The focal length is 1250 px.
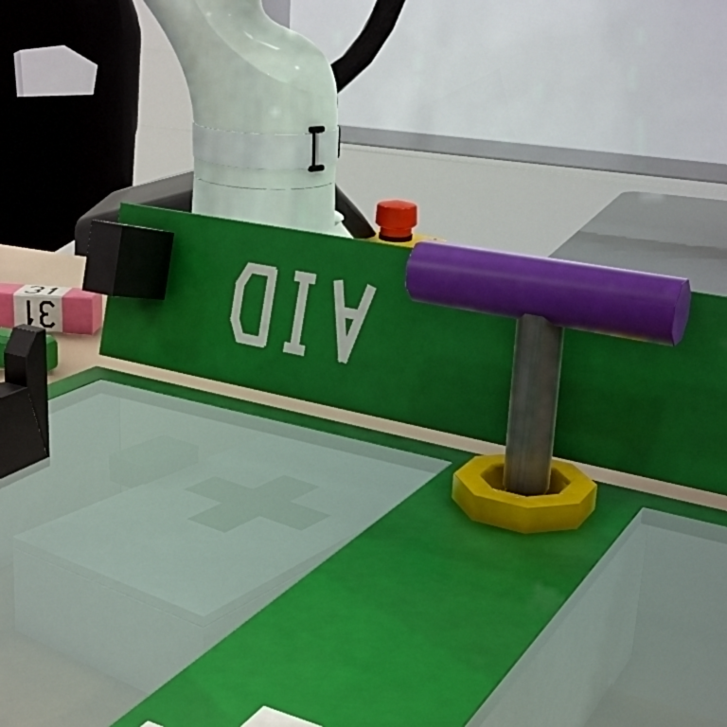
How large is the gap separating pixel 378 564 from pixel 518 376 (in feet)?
0.196

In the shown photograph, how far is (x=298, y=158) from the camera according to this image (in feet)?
3.041

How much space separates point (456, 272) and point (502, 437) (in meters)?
0.065

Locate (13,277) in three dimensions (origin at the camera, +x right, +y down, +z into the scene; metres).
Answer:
(-0.201, -0.049, 0.720)

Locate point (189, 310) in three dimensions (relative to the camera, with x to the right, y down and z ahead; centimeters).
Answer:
(-5.5, -1.7, 40.0)

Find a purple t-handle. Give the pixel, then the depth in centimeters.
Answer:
(455, 282), 30.9 centimeters

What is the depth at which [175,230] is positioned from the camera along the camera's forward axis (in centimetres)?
40.2

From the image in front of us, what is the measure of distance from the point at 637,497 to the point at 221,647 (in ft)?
0.432

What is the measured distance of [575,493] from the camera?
0.314 metres

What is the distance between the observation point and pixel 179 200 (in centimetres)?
133.9

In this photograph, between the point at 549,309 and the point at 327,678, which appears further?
the point at 549,309

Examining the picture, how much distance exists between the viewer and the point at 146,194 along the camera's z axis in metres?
1.441

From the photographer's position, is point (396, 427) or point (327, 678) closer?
point (327, 678)

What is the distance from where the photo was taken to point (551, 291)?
297 mm

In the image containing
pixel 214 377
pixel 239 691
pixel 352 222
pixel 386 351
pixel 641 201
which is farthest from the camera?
pixel 641 201

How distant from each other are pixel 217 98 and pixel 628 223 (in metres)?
0.674

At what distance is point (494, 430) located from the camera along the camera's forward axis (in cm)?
35.5

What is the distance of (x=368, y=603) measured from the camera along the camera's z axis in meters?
0.270
